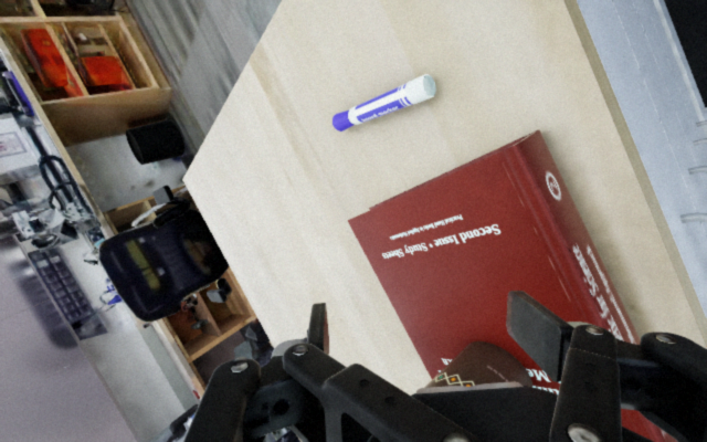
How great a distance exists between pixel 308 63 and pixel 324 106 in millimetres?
48

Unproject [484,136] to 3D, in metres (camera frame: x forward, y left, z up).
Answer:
(0.257, -0.104, 0.067)

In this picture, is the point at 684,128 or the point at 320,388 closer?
the point at 320,388

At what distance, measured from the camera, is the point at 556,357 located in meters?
0.119

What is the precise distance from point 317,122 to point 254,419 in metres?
0.336

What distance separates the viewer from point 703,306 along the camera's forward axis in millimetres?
240

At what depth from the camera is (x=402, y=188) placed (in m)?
0.336

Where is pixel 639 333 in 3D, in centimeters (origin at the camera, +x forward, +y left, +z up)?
(23.8, -21.0, -8.2)

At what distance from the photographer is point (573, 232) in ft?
0.711

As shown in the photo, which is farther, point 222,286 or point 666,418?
point 222,286

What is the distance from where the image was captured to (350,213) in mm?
410

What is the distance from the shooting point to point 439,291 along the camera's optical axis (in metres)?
0.305

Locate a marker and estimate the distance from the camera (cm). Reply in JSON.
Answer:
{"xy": [389, 105], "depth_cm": 28.4}

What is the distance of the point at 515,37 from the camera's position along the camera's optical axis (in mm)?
217

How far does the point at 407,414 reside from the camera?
0.239 ft

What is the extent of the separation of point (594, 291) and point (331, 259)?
331mm

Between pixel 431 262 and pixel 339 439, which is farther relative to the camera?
pixel 431 262

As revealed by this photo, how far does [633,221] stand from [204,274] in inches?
72.56
